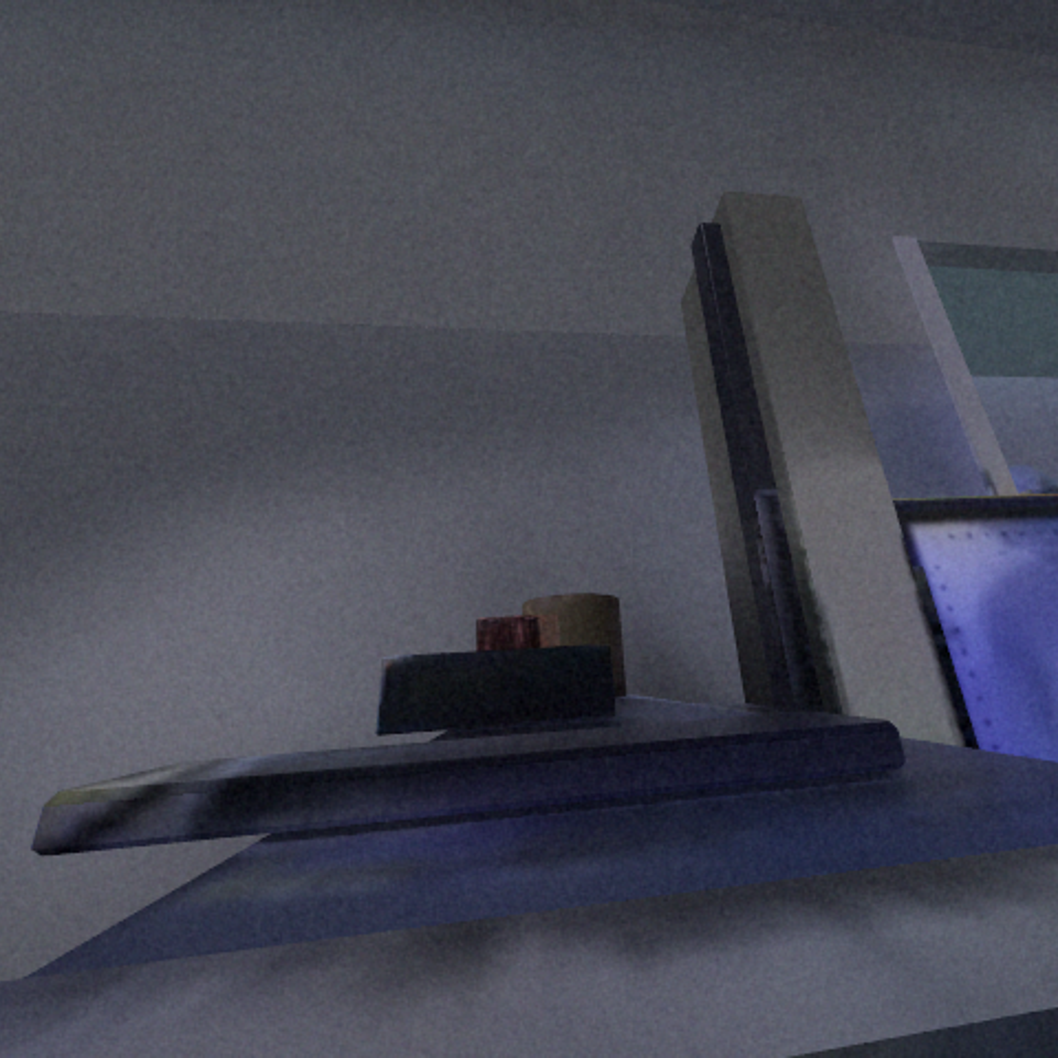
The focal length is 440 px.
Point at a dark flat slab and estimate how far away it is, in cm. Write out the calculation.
Location: (375, 781)
Endpoints: (39, 816), (897, 729)
Span in the image = sqrt((897 - 39)**2 + (816 - 729)**2) = 862 px
Actual span ~ 11.9 cm
Depth = focal length * actual span / span in the image = 440 * 11.9 / 862 = 6.1 cm
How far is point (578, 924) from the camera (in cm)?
2.9
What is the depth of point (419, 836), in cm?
5.6
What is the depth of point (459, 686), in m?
0.179
